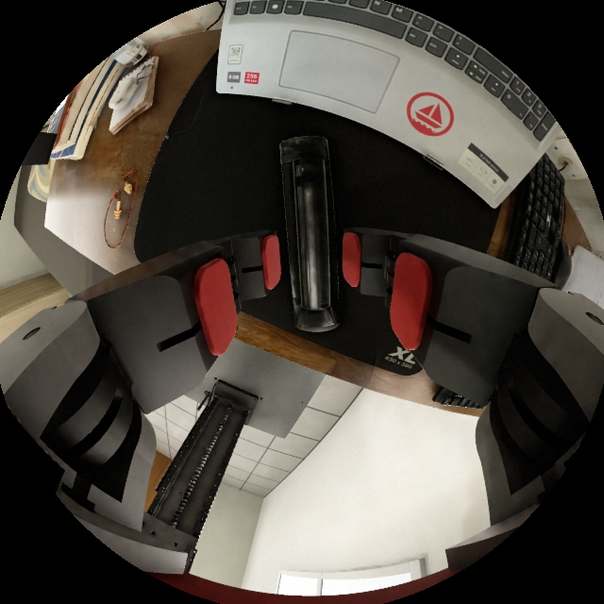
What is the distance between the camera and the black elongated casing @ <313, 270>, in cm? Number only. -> 19
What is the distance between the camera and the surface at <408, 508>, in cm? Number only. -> 38
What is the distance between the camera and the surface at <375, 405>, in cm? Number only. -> 94
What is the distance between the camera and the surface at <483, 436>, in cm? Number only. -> 3
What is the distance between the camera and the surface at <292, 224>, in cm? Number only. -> 20
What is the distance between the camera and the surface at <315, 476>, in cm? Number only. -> 110
